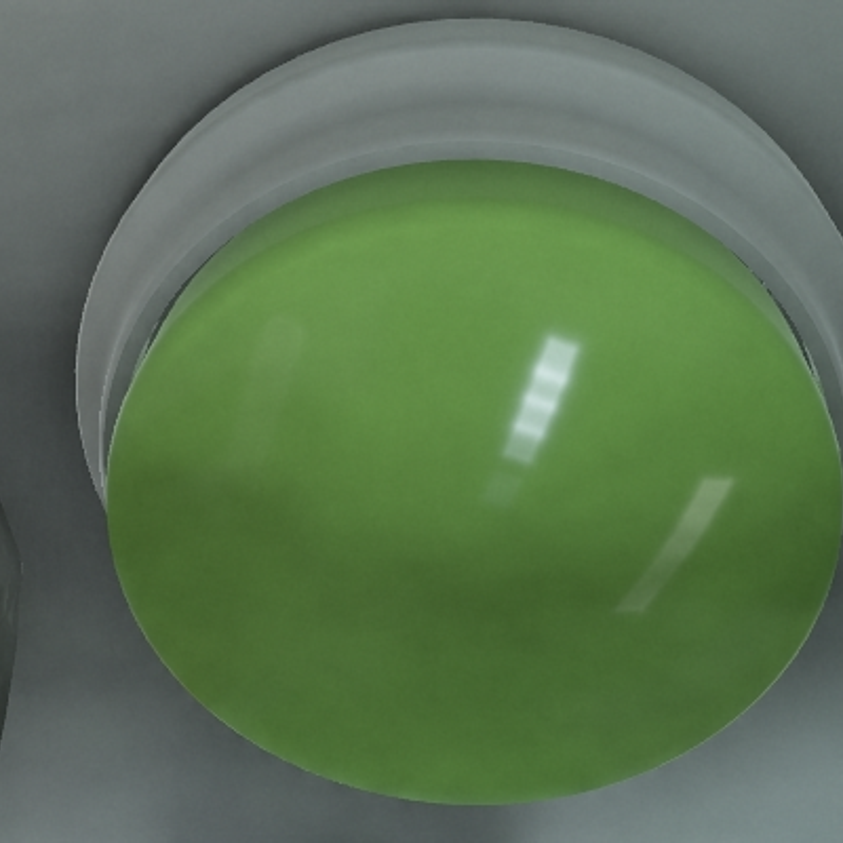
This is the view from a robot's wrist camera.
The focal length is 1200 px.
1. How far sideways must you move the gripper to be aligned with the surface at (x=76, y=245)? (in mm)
left: 44 mm
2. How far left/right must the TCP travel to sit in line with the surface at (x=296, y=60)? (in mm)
left: 18 mm
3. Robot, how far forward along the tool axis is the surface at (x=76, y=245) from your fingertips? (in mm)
24 mm
